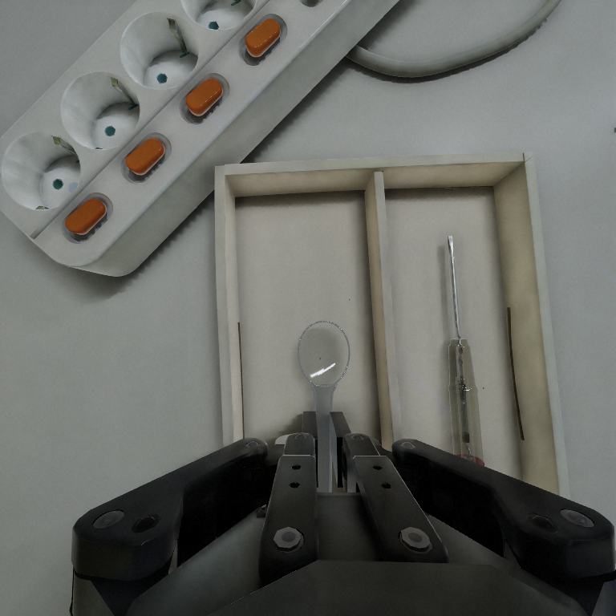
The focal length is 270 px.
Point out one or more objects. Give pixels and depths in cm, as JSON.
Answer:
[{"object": "power strip cord", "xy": [429, 69], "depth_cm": 17.2}, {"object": "screwdriver", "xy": [472, 444], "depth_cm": 14.8}]

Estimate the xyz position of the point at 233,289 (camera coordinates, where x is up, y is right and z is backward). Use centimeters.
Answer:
(1.1, -4.3, -15.5)

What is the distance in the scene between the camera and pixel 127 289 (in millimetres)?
168

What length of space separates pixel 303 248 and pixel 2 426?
213 mm

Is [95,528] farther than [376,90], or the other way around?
[376,90]

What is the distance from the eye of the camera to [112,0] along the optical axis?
17.8 centimetres

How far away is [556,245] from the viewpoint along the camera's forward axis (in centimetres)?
17.4

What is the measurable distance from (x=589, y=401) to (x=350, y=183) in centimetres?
20.2

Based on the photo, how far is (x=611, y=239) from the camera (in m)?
0.175

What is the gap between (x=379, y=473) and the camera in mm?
77

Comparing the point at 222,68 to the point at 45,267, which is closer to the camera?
the point at 222,68

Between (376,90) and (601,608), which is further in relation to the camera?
(376,90)

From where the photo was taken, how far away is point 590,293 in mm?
173

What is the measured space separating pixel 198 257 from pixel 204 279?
0.015 metres

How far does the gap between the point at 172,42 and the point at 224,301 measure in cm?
14.5

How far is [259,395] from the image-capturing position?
163mm

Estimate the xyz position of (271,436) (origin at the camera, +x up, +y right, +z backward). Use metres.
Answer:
(-0.078, -0.022, -0.162)

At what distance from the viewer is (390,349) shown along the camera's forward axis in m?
0.144
